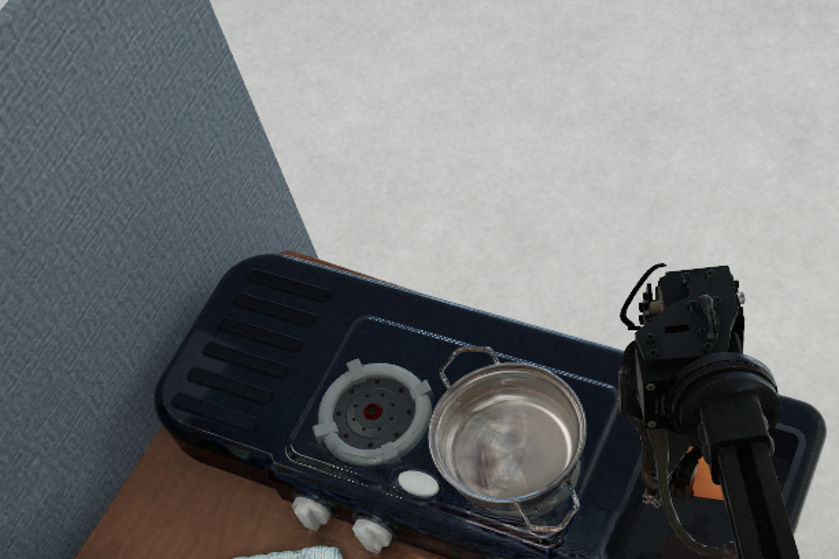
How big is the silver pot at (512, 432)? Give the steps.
True size ≈ 10.1 cm
Edge pixels: (482, 506), (537, 365)
Size in pixels = √((537 - 482)² + (506 - 365)²) = 151 px
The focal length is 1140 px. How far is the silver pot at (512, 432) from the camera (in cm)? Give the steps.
Distance = focal length · true size / size in pixels = 1140 · 10.1 / 151 = 76.3 cm
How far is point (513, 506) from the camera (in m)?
0.72
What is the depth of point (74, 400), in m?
0.81
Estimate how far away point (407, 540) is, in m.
0.79
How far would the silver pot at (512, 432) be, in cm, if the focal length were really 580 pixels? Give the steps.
Distance = focal length · true size / size in pixels = 580 · 10.1 / 151 = 38.8 cm
